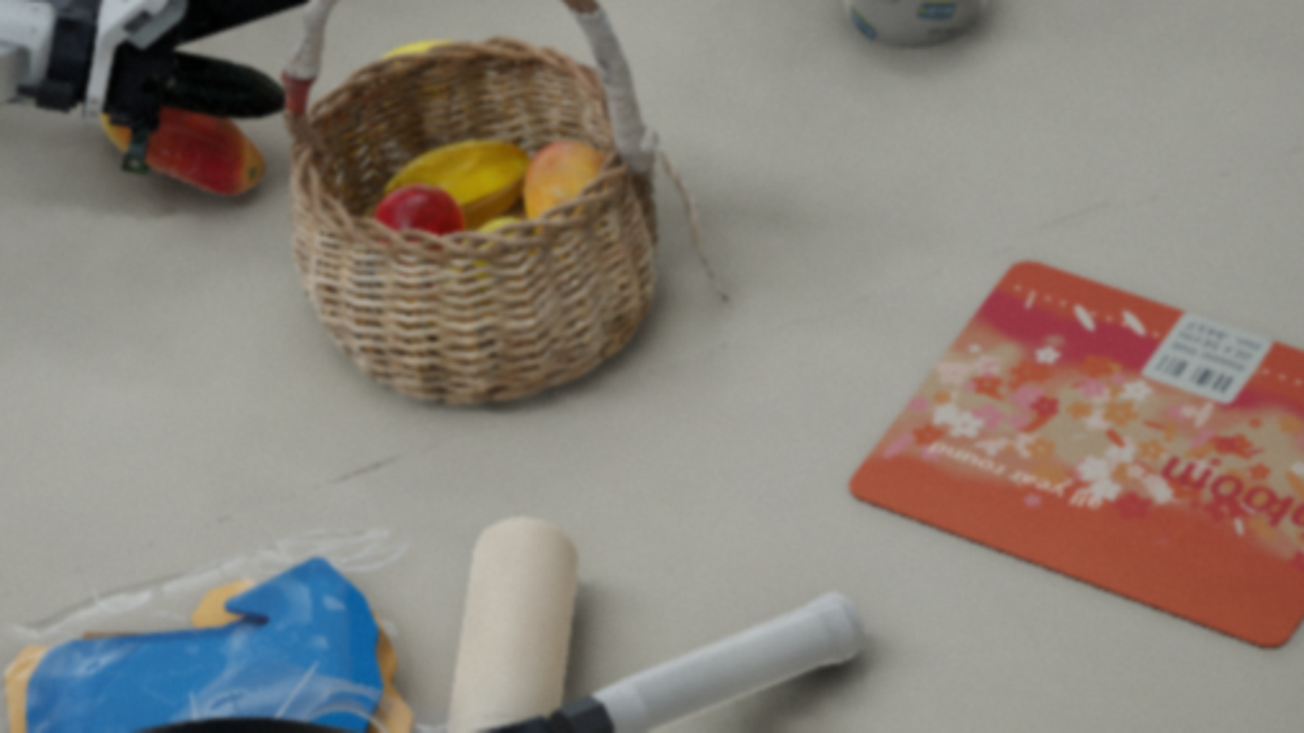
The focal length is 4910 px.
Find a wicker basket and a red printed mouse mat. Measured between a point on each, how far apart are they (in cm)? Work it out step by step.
Wicker basket: at (515, 351), depth ≈ 273.0 cm
Red printed mouse mat: at (1130, 417), depth ≈ 270.6 cm
Difference across the image ≈ 34.2 cm
Depth difference = 273.0 - 270.6 = 2.4 cm
Total distance = √(difference across the image² + depth difference²) = √(34.2² + 2.4²) = 34.3 cm
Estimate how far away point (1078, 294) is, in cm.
278.1
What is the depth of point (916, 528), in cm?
266.2
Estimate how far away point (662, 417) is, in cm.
274.1
